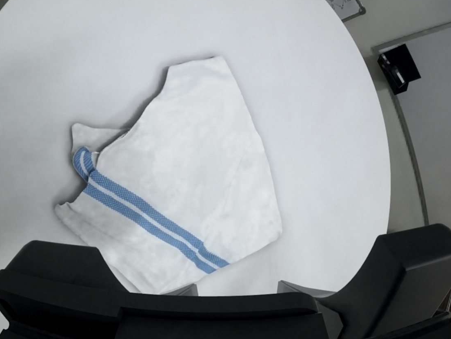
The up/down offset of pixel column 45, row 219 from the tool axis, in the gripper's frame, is 1.0 centimeters down.
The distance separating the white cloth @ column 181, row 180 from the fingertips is 15.1 centimeters.
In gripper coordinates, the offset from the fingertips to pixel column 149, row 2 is 10.4 centimeters left, 18.9 centimeters up and 23.2 centimeters forward.
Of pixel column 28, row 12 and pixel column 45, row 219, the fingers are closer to pixel column 45, row 219.
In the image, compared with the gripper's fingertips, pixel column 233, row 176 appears higher.
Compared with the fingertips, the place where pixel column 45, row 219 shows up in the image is higher.
